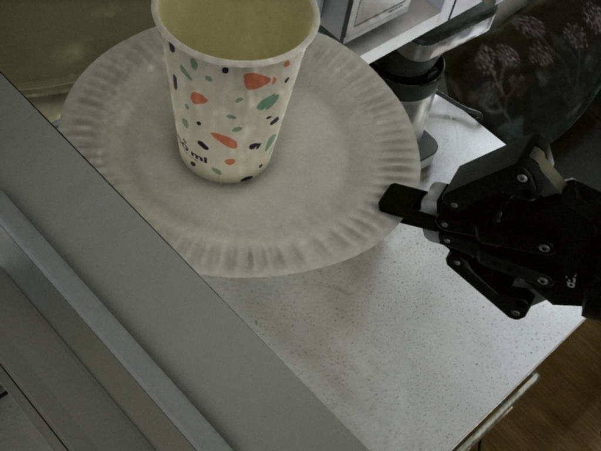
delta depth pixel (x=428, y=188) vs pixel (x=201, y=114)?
879 mm.

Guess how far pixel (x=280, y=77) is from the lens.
393 mm.

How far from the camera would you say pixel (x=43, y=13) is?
584 mm.

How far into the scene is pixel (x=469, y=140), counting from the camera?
1371 mm.

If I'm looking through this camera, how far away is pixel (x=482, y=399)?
1068 mm.

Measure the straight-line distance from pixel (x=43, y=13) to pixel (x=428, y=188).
828 mm.

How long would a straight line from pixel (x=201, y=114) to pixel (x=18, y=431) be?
706 mm.

